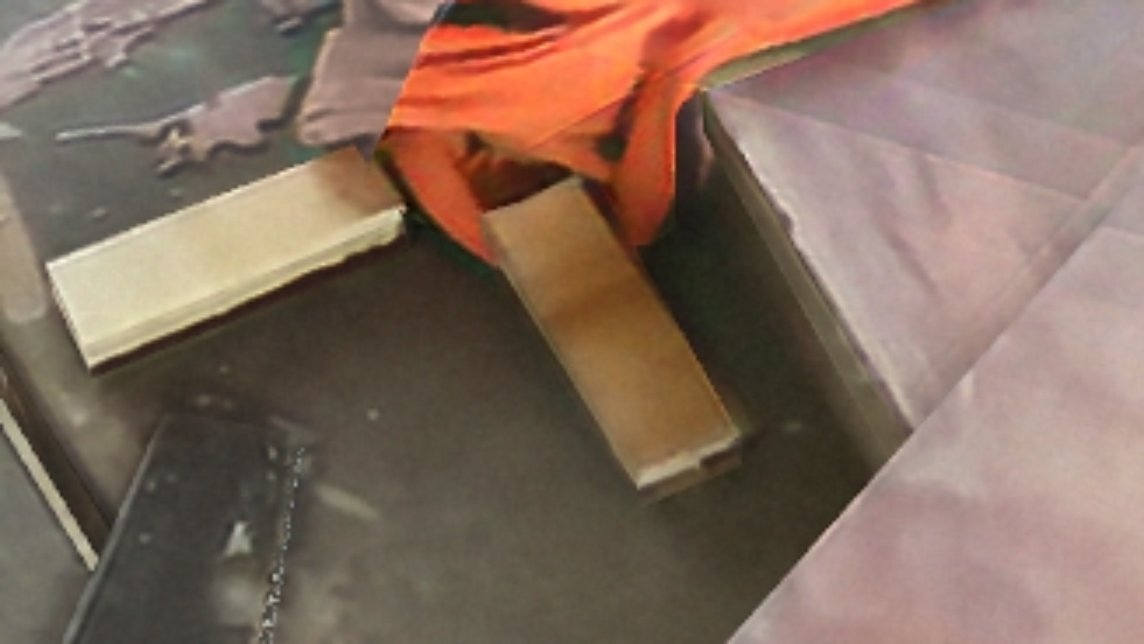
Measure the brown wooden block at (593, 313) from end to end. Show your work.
Physical span ≈ 7.7 cm
Opposite edges: (530, 199), (689, 485)
Apparent span = √((689 - 530)² + (485 - 199)²) = 327 px
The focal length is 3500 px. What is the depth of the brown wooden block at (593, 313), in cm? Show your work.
Depth = focal length · physical span / apparent span = 3500 · 7.7 / 327 = 82.4 cm
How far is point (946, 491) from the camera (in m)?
0.71
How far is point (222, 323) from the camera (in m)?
0.81
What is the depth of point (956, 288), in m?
0.76
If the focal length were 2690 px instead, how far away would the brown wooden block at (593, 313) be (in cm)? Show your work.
Depth = focal length · physical span / apparent span = 2690 · 7.7 / 327 = 63.3 cm
